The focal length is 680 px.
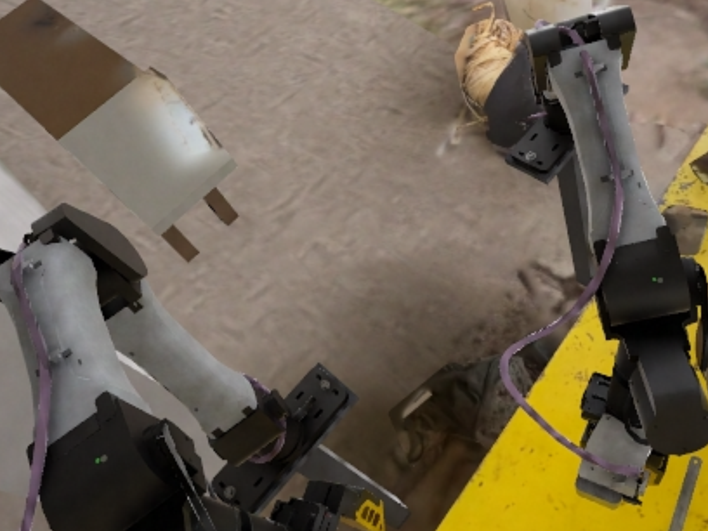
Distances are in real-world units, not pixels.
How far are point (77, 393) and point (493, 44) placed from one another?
60.66 inches

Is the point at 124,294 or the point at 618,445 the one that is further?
the point at 124,294

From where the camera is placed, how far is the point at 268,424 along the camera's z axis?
782 mm

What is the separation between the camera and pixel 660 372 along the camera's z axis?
52.3 centimetres

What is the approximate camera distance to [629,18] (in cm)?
55.4

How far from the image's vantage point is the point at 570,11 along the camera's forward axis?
198.6 cm

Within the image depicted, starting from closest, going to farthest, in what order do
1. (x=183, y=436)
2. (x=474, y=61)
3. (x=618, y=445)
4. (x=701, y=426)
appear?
(x=183, y=436), (x=701, y=426), (x=618, y=445), (x=474, y=61)

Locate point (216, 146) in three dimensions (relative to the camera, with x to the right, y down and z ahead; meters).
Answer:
(-0.288, -0.252, 1.464)

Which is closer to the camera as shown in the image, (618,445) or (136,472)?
(136,472)

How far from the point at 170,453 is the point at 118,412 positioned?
44mm

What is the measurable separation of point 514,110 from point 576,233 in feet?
1.550

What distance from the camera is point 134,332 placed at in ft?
2.214

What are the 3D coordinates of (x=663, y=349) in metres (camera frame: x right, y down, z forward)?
(0.255, 0.070, 0.540)

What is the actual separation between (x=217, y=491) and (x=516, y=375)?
0.670m

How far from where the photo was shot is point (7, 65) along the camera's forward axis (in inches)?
75.55

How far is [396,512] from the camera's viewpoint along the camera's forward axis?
4.104 ft

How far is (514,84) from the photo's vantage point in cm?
159.2
